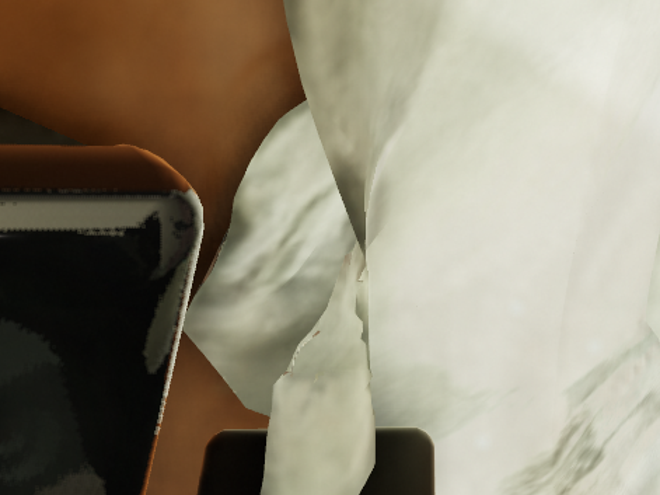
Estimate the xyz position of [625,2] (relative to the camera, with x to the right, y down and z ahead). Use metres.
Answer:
(0.023, -0.019, 0.097)

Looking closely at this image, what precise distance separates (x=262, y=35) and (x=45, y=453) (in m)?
0.04

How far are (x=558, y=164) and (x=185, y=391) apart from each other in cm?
5.1

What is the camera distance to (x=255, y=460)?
10.2 centimetres

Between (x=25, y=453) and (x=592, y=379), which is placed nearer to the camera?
(x=25, y=453)

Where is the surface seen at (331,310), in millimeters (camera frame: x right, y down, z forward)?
(0, 5, 98)

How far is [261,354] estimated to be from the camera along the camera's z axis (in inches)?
5.18

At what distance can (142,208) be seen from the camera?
0.09 m

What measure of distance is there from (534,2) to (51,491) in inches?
2.09

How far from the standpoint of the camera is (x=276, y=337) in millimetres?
130

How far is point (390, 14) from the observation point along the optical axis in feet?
0.28

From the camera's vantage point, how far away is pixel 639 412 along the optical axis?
0.506 ft

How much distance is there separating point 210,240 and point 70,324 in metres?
0.04

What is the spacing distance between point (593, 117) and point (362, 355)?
2.8 centimetres

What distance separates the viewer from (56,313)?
87 millimetres

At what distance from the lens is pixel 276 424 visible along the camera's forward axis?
0.10 meters

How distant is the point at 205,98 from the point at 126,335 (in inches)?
1.12

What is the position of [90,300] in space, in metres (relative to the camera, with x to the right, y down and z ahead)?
(-0.017, 0.004, 0.087)

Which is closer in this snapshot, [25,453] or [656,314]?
[25,453]

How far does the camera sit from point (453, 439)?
12.1 centimetres

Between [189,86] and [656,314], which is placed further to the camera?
[656,314]
